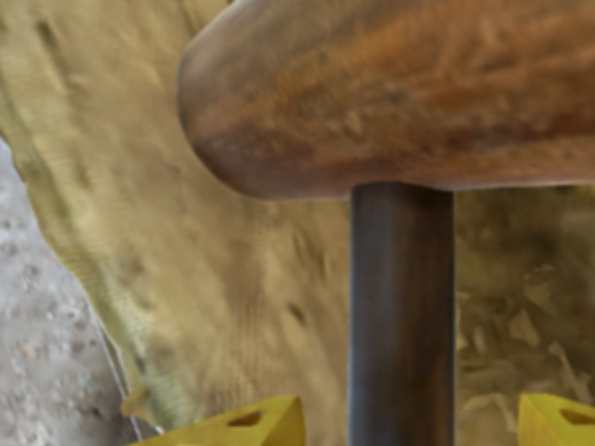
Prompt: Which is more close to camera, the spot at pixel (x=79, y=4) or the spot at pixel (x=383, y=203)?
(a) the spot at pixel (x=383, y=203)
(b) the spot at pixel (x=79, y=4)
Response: a

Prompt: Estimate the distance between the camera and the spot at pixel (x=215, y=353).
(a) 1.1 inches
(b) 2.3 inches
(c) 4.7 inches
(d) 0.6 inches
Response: c

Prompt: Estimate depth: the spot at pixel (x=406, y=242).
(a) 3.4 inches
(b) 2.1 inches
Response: a

